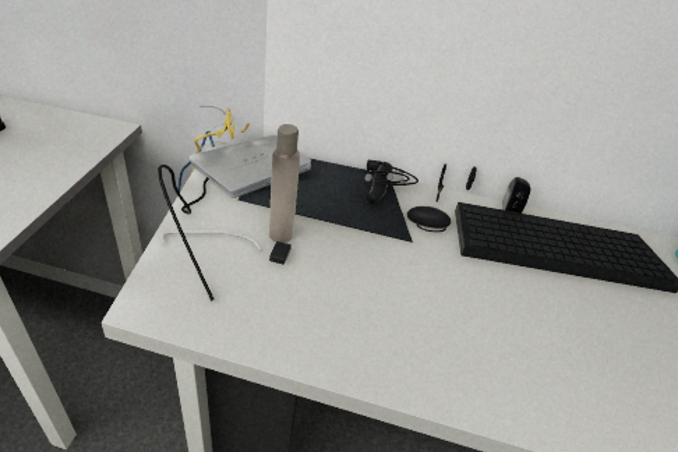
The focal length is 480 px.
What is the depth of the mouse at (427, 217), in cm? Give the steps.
Physical size ≈ 8.5 cm
Opposite edges: (407, 215), (450, 221)
Size in pixels = √((450 − 407)² + (221 − 215)²) = 43 px
Distance = focal length × physical size ÷ size in pixels = 480 × 8.5 ÷ 43 = 94.9 cm
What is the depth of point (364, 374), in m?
0.727
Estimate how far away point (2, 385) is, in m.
1.514
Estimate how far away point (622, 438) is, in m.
0.671
